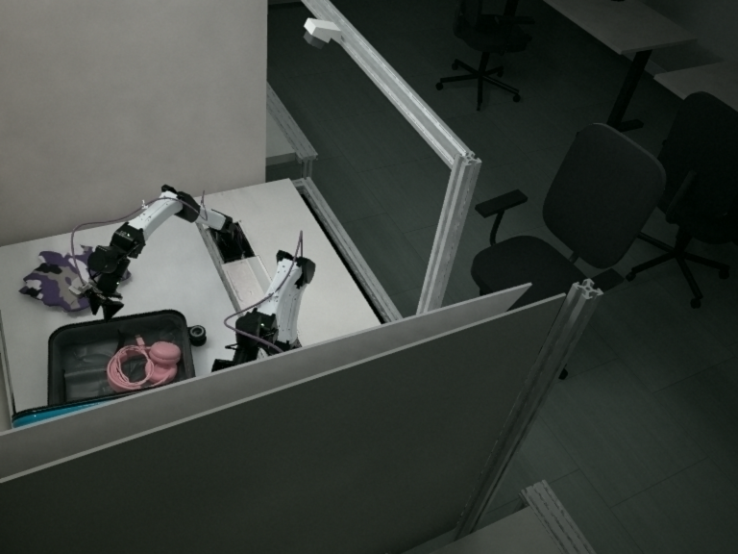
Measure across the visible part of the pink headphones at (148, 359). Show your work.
True size ≈ 21.1 cm
Edges: (107, 367), (180, 354)
Size in the image = √((180 − 107)² + (367 − 354)²) = 74 px
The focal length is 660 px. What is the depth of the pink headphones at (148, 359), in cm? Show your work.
Distance = focal length × true size ÷ size in the image = 660 × 21.1 ÷ 74 = 188.2 cm
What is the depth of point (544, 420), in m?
3.02
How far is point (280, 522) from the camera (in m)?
1.31
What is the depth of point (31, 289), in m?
2.20
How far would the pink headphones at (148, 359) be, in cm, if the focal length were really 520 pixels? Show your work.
Distance = focal length × true size ÷ size in the image = 520 × 21.1 ÷ 74 = 148.3 cm
